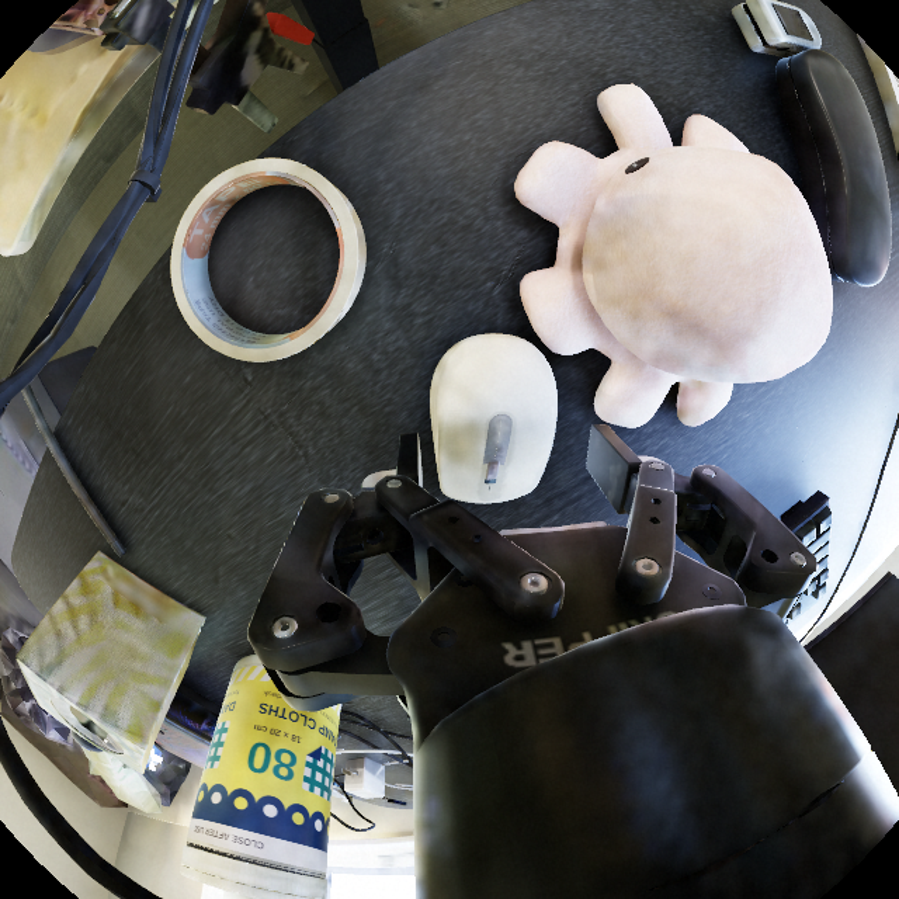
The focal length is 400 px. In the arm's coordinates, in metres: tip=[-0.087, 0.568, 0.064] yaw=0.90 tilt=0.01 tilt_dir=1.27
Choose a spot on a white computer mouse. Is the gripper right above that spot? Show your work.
White computer mouse: pixel (499, 440)
Where the gripper would land: (499, 433)
Offset right in the picture ≈ 0.000 m
Offset up in the picture ≈ -0.004 m
Picture right, in the arm's axes = (cos(yaw), sin(yaw)) = (cos(0.90), sin(0.90)) = (0.622, 0.783)
Picture up, in the arm's axes = (-sin(yaw), cos(yaw)) = (-0.783, 0.622)
Move = offset right × picture right + offset up × picture up = 0.000 × (0.622, 0.783) + (-0.004) × (-0.783, 0.622) = (0.003, -0.002) m
Target = tip + move = (-0.087, 0.568) + (0.003, -0.002) = (-0.084, 0.566) m
Length of the move = √(0.003² + (-0.002)²) = 0.004 m
Lined up (within 0.02 m)? 0.004 < 0.02, so yes
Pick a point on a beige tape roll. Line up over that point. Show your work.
Beige tape roll: pixel (186, 292)
Where the gripper would land: (499, 433)
Offset right in the picture ≈ -0.142 m
Offset up in the picture ≈ 0.076 m
Picture right, in the arm's axes = (cos(yaw), sin(yaw)) = (cos(0.90), sin(0.90)) = (0.622, 0.783)
Picture up, in the arm's axes = (-sin(yaw), cos(yaw)) = (-0.783, 0.622)
Move = offset right × picture right + offset up × picture up = -0.142 × (0.622, 0.783) + 0.076 × (-0.783, 0.622) = (-0.148, -0.064) m
Target = tip + move = (-0.087, 0.568) + (-0.148, -0.064) = (-0.235, 0.504) m
Length of the move = √((-0.148)² + (-0.064)²) = 0.161 m
Lined up already (within 0.02 m)? 0.161 ≥ 0.02, so no
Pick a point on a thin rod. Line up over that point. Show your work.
Thin rod: pixel (27, 394)
Where the gripper would land: (499, 433)
Offset right in the picture ≈ -0.321 m
Offset up in the picture ≈ 0.041 m
Picture right, in the arm's axes = (cos(yaw), sin(yaw)) = (cos(0.90), sin(0.90)) = (0.622, 0.783)
Picture up, in the arm's axes = (-sin(yaw), cos(yaw)) = (-0.783, 0.622)
Move = offset right × picture right + offset up × picture up = -0.321 × (0.622, 0.783) + 0.041 × (-0.783, 0.622) = (-0.232, -0.226) m
Target = tip + move = (-0.087, 0.568) + (-0.232, -0.226) = (-0.319, 0.342) m
Length of the move = √((-0.232)² + (-0.226)²) = 0.324 m
Lined up already (within 0.02 m)? 0.324 ≥ 0.02, so no
